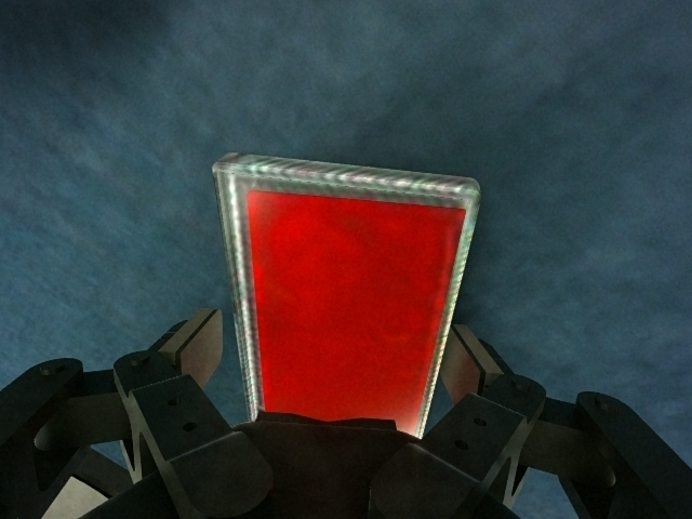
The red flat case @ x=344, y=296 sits 0.134m from the camera.
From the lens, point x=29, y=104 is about 0.131m away.
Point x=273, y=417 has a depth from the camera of 0.083m.
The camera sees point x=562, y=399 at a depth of 0.155m.
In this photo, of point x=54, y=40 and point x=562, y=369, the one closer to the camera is point x=54, y=40.
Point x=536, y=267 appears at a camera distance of 0.130m.
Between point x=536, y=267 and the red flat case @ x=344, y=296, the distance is 0.066m.
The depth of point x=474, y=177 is 0.119m.
